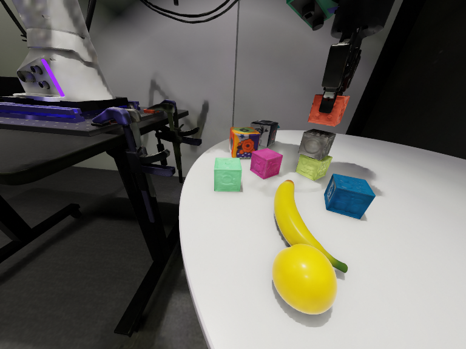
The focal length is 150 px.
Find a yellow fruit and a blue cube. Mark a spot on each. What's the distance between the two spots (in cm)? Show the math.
Yellow fruit: at (307, 277), depth ≈ 13.0 cm
Blue cube: at (343, 192), depth ≈ 25.5 cm
Gap across the image ≈ 13.6 cm
Depth gap = 25.5 - 13.0 = 12.5 cm
Total distance = sqrt(gap across the image^2 + depth gap^2) = sqrt(13.6^2 + 12.5^2) = 18.5 cm
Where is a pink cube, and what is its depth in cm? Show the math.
Location: (267, 165)
Edges: (250, 162), (280, 165)
Size in the image = sqrt((280 - 250)^2 + (165 - 162)^2) = 30 px
Physical size ≈ 7.5 cm
Distance from the camera = focal length * physical size / size in the image = 150 * 7.5 / 30 = 37.5 cm
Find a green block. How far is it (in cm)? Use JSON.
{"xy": [226, 176], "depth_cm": 29.4}
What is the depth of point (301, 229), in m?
0.200
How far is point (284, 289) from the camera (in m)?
0.139
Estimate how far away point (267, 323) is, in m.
0.143
